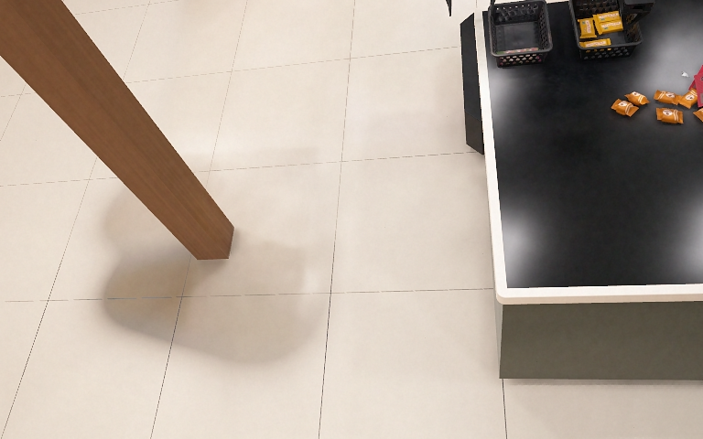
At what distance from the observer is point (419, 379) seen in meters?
1.998

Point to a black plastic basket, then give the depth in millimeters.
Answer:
(531, 34), 1606 millimeters

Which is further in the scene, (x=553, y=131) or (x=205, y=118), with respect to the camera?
(x=205, y=118)

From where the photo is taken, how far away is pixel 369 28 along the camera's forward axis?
292.5 cm

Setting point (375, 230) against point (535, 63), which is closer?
point (535, 63)

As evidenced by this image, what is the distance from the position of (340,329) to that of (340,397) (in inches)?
9.70

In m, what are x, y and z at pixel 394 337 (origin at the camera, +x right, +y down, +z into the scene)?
(0.156, 0.423, 2.091)

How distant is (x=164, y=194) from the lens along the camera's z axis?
6.515ft

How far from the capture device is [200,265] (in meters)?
2.414

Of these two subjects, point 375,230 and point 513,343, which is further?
point 375,230

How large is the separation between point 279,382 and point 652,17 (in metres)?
1.639

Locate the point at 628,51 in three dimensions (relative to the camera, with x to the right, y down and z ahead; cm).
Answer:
(70.4, -42.7, 147.8)

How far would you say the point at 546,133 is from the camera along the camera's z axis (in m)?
1.436

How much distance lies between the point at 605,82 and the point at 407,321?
3.459 feet

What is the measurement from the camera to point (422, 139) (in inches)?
98.80

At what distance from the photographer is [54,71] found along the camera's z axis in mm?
1491

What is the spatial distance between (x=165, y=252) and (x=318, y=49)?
49.49 inches

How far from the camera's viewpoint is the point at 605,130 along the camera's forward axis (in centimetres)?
140.6
